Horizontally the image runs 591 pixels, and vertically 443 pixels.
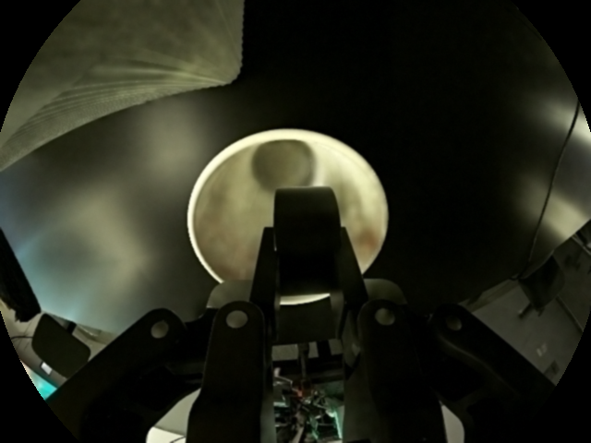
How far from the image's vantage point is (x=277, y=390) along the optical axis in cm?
37.3

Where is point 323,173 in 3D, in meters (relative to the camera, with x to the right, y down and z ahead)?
(0.021, -0.035, 0.155)

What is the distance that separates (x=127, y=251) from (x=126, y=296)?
0.114 meters

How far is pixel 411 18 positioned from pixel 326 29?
8.5 centimetres

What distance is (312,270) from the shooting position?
7.0 cm

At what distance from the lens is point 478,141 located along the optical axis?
16.8 cm

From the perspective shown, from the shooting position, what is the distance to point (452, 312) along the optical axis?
40 millimetres

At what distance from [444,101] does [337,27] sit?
12.2cm

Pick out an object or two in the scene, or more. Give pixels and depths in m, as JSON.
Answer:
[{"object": "black tape roll", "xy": [295, 239], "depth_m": 0.069}]

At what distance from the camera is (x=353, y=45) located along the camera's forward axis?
0.125 m

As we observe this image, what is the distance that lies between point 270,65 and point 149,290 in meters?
0.313

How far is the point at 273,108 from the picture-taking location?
0.151 m

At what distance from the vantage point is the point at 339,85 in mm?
143

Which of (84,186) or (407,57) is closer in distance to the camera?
(407,57)

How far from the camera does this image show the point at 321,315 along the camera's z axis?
288 millimetres

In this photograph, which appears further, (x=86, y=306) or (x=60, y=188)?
(x=86, y=306)

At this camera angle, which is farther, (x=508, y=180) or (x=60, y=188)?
(x=508, y=180)

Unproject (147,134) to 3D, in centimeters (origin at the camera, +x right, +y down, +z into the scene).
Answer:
(-13.3, -7.9, 14.8)
